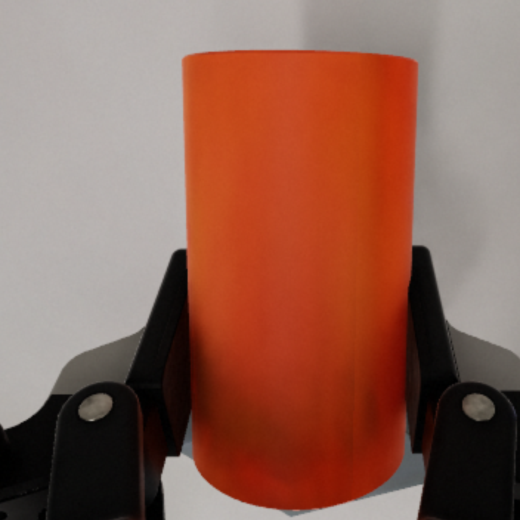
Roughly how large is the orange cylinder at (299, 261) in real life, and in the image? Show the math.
Actual size ≈ 7.9 cm
Endpoints: (299, 50), (299, 509)
Apparent size = 509 − 50 = 459 px
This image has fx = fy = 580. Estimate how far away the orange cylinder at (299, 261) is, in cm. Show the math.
Distance = focal length × actual size ÷ apparent size = 580 × 7.9 ÷ 459 = 10.0 cm
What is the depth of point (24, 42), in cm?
20.7
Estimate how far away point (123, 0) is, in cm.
19.7
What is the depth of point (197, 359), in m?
0.11
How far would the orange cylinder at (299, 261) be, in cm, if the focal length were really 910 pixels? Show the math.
Distance = focal length × actual size ÷ apparent size = 910 × 7.9 ÷ 459 = 15.7 cm
